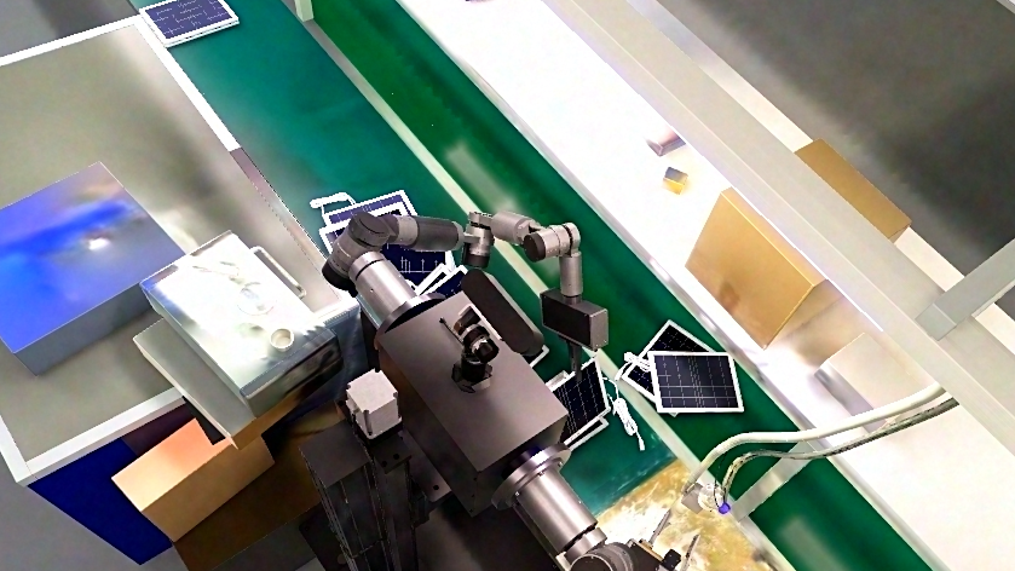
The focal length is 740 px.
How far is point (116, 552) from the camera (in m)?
2.15
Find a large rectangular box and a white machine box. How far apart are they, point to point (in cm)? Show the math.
Large rectangular box: pixel (46, 267), depth ≈ 162.5 cm
White machine box: pixel (199, 309), depth ≈ 155.2 cm
Offset in the image plane ≈ 38.2 cm
Depth offset = 162.5 − 155.2 = 7.3 cm
Distance = √(offset in the image plane² + depth offset²) = √(38.2² + 7.3²) = 38.9 cm
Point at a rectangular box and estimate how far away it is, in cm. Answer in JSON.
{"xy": [178, 358], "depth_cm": 159.5}
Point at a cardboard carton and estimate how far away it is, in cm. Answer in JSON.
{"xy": [201, 469], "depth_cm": 167.2}
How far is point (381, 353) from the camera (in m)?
1.23
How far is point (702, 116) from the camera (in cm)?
79.6
